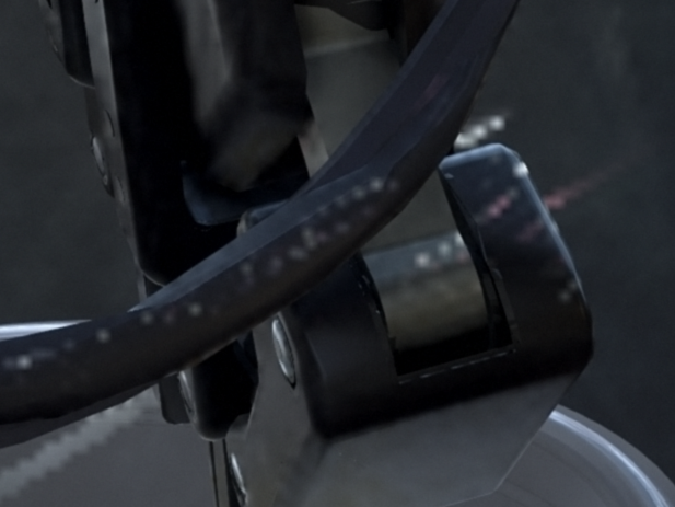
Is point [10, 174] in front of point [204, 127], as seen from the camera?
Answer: Nope.
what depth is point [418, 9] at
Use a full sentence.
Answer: The distance between the lens and point [418, 9] is 24.1cm.
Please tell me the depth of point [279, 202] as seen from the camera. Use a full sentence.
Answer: Point [279, 202] is at a depth of 24.6cm.
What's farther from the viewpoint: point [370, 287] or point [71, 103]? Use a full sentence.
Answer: Comparing point [71, 103] and point [370, 287], the more distant object is point [71, 103].
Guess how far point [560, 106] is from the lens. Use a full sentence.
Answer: Point [560, 106] sits 57.7cm from the camera.
